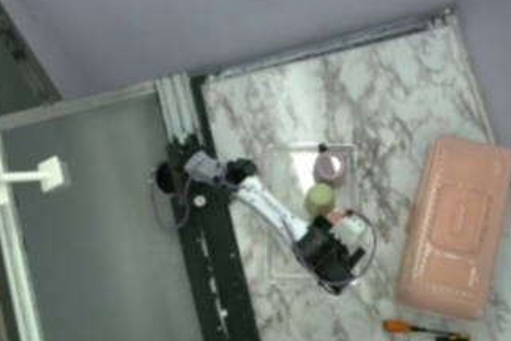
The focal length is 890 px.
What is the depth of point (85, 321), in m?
2.336
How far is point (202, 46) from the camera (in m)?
2.353
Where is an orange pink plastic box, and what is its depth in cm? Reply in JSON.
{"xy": [470, 177], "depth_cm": 211.1}
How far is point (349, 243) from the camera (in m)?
2.046
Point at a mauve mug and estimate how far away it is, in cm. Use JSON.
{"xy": [336, 171], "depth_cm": 227.7}
